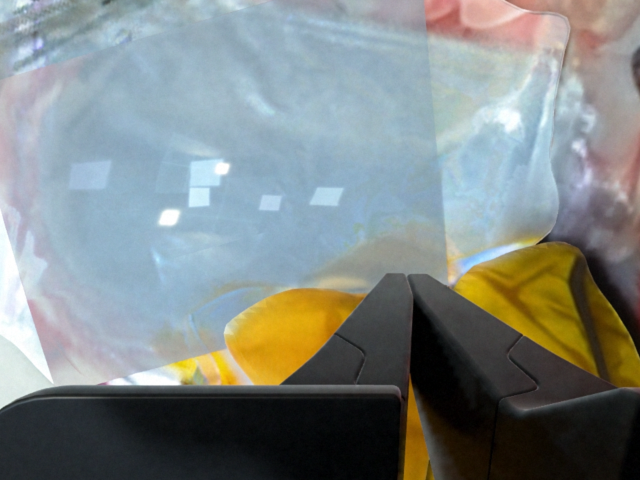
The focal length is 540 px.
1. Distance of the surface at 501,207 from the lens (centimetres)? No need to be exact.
About 27 centimetres.
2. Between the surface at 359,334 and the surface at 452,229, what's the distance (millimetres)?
About 207 millimetres.
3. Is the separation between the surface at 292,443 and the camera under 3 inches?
Yes.
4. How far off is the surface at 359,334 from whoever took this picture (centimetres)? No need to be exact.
About 8 centimetres.
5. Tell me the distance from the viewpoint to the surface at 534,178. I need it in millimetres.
About 261 millimetres.
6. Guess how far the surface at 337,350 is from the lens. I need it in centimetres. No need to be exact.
About 7 centimetres.
